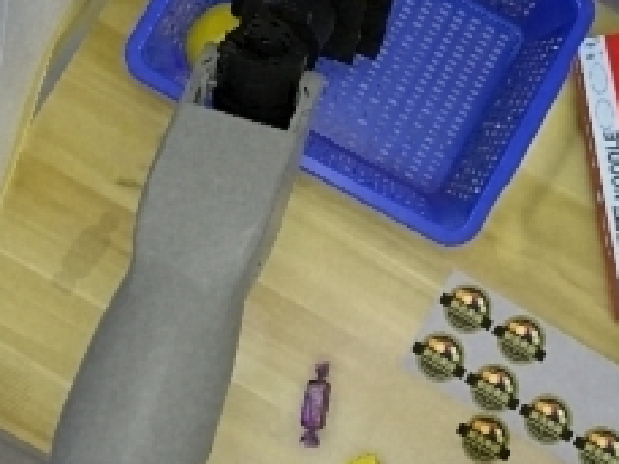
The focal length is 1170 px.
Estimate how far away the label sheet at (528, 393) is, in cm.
112.7
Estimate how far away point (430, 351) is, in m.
1.12
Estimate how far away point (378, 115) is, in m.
1.13
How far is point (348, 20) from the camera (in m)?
0.97
